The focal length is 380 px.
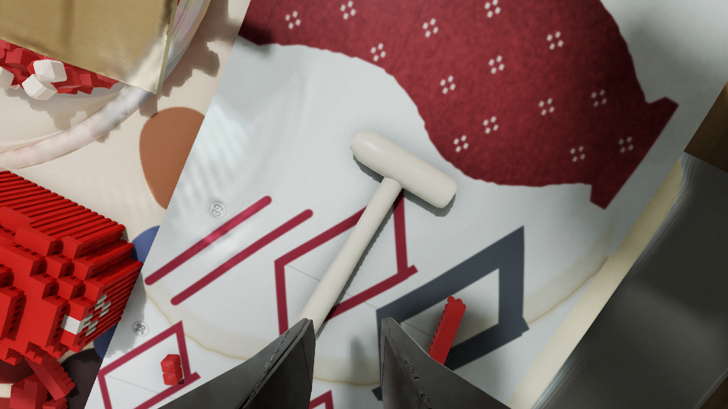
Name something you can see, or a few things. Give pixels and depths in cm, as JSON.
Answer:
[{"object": "small red brick", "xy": [172, 367], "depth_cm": 18.6}, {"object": "small white brick", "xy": [54, 68], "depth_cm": 13.8}, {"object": "white hammer", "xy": [408, 172], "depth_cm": 15.0}, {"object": "red brick bar", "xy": [440, 351], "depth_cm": 17.3}]

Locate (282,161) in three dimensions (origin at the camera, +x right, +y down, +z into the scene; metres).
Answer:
(-0.036, -0.019, 0.166)

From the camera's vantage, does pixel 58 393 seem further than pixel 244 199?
Yes

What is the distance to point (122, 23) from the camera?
4.17 inches

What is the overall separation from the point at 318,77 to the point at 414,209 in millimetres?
70

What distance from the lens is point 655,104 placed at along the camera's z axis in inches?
5.97

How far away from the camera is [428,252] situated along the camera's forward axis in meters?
0.171

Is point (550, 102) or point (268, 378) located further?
point (550, 102)

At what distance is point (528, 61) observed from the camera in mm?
151

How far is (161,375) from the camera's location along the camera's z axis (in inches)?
7.68

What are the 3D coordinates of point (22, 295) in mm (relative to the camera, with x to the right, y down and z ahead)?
(-133, 35, 146)

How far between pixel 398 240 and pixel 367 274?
2.2 centimetres

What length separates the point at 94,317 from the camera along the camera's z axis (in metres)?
0.164

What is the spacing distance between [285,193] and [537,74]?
0.383 ft

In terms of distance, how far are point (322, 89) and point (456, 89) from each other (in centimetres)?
5.5

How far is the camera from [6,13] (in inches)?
4.23

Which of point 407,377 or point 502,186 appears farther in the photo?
point 502,186

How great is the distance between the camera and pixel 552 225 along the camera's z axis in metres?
0.164
